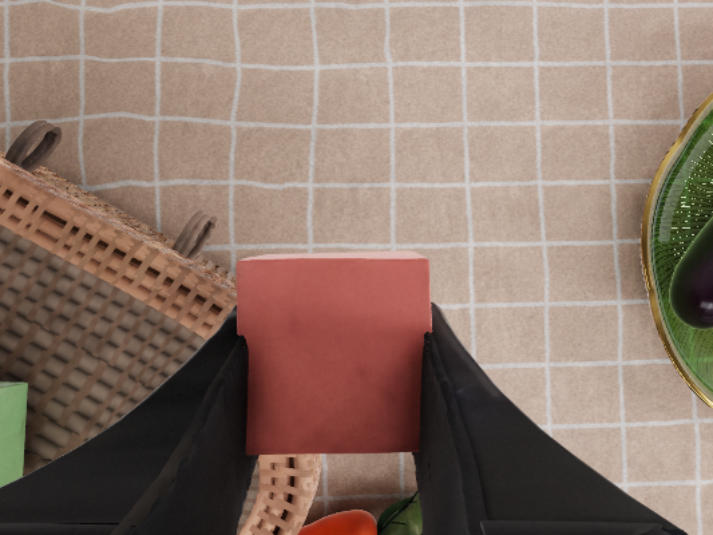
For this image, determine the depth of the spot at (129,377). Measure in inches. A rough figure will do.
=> About 9 in
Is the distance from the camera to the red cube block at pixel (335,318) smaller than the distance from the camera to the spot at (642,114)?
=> Yes
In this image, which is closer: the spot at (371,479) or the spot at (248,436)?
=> The spot at (248,436)
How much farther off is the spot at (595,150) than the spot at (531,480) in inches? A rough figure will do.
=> About 13 in
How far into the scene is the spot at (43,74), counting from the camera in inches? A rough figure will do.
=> About 15 in
